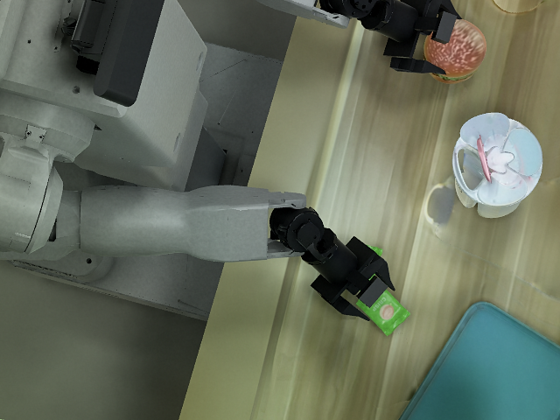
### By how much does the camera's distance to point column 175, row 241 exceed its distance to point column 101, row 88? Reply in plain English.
I'd say 0.61 m.

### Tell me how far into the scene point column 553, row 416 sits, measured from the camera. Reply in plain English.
3.12 m or so.

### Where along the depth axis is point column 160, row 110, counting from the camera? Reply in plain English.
Point column 160, row 110 sits about 2.64 m away.

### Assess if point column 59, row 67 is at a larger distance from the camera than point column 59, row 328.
No

